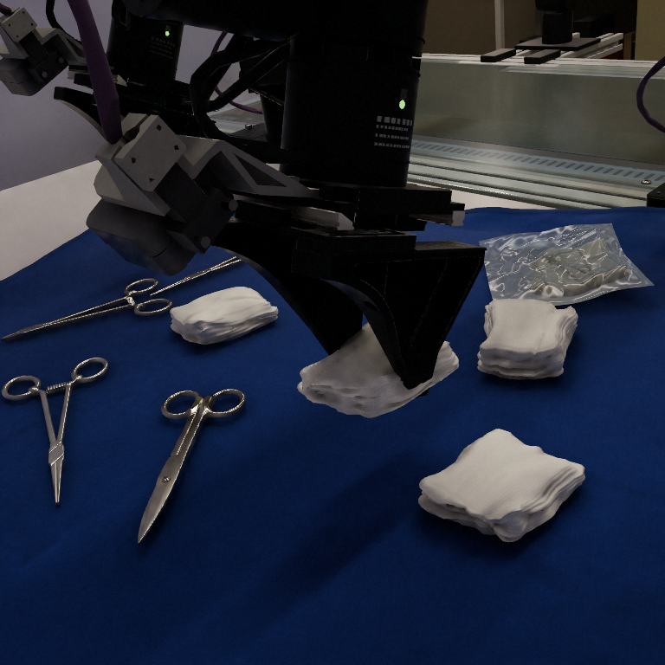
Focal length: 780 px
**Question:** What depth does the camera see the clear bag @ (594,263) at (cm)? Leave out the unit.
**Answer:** 58.2

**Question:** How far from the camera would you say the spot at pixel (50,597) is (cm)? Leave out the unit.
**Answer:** 37.2

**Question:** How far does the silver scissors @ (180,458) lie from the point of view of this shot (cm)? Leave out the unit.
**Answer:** 44.4

